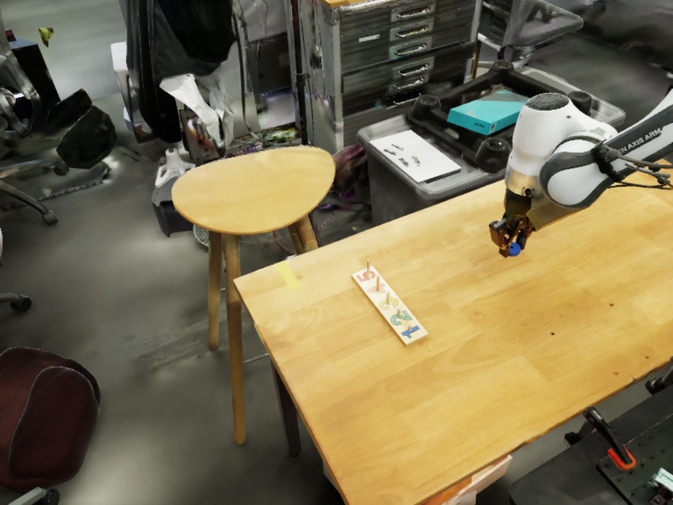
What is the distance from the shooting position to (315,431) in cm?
97.2

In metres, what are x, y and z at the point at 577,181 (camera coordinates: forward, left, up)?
(0.869, -0.378, 0.110)

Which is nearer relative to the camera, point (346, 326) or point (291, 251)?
point (346, 326)

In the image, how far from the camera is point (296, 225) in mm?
1416

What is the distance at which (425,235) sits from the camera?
52.08 inches

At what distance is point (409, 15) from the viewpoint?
6.976 ft

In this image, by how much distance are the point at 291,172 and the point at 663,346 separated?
0.93m

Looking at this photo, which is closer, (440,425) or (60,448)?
(440,425)

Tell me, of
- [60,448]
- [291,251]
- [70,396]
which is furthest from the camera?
[291,251]

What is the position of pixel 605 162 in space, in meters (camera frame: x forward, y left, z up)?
(0.834, -0.405, 0.135)

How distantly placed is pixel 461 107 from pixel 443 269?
965mm

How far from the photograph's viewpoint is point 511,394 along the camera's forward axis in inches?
39.96

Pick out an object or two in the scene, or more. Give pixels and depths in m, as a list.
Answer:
- stool (222, 202): 1.379 m

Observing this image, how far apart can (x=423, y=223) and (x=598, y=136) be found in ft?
1.66

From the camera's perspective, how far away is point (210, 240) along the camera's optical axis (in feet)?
5.20

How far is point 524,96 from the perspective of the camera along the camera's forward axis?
2.24 meters

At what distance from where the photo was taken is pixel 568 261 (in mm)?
1251

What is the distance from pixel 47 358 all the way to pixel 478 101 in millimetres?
1794
